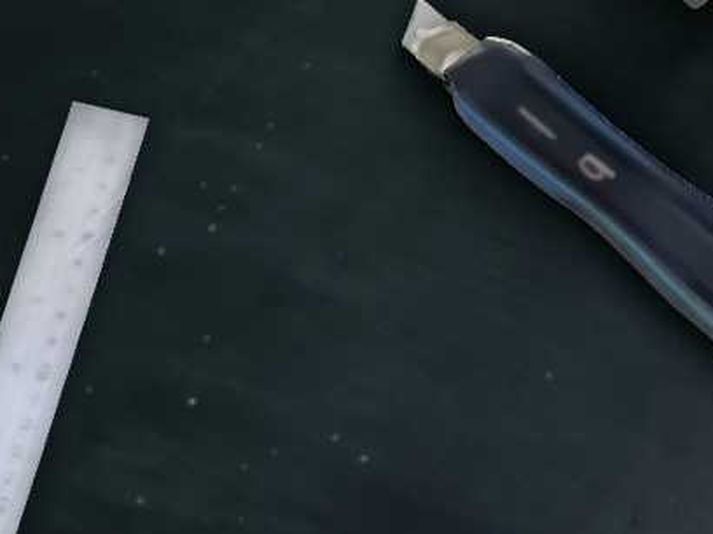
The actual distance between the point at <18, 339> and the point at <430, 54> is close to 0.6 feet.
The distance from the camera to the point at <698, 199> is 5.2 feet.
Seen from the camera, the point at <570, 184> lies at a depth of 5.2 feet.
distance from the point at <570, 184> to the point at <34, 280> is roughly 0.6 feet
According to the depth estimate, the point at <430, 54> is 5.3 feet from the camera.
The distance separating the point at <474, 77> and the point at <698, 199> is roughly 0.3 feet.
